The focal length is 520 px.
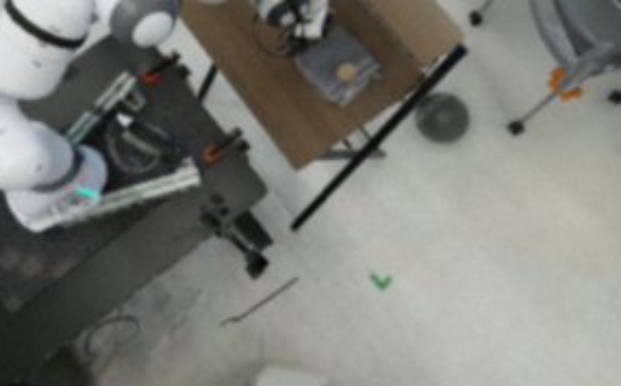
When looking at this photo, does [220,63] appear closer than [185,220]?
No

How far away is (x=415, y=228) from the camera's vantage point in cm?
204.6

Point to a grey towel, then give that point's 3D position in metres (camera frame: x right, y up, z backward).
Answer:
(324, 66), at (0.042, 0.342, -1.401)

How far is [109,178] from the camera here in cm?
128.9

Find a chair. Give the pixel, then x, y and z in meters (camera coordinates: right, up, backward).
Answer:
(611, 29), at (0.860, 0.467, -1.440)

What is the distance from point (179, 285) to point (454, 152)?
3.971 ft

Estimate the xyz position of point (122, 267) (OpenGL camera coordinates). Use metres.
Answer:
(-0.438, -0.176, -1.253)

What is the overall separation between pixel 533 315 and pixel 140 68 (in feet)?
5.374

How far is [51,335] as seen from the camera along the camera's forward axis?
122.2 centimetres

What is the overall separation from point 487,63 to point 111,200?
1.653 m

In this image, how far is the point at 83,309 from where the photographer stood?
1.234 metres

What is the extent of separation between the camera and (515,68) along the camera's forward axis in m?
2.193

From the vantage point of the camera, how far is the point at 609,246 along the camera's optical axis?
2.026 metres

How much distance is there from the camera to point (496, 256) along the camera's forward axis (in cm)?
202.0

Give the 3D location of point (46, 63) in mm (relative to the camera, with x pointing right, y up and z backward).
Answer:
(-396, 195, -809)

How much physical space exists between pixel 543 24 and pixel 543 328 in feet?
3.684

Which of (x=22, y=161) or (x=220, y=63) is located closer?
(x=22, y=161)

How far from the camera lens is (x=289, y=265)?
201.9cm

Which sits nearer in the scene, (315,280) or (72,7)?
(72,7)
